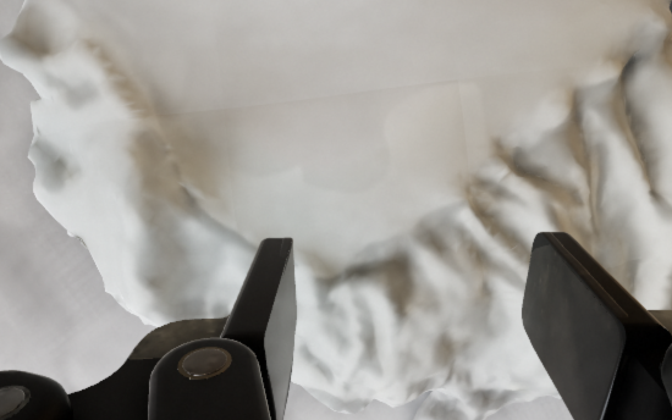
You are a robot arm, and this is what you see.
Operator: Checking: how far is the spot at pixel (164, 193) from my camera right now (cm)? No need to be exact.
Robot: Around 22cm.
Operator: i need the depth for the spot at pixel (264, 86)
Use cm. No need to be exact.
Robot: The depth is 25cm.
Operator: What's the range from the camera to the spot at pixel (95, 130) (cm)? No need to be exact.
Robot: I'd estimate 25cm.
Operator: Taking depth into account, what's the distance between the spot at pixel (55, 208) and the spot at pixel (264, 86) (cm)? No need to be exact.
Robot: They're about 13cm apart.
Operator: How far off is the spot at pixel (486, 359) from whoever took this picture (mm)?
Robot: About 266mm.
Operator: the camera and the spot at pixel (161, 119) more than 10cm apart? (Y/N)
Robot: Y.
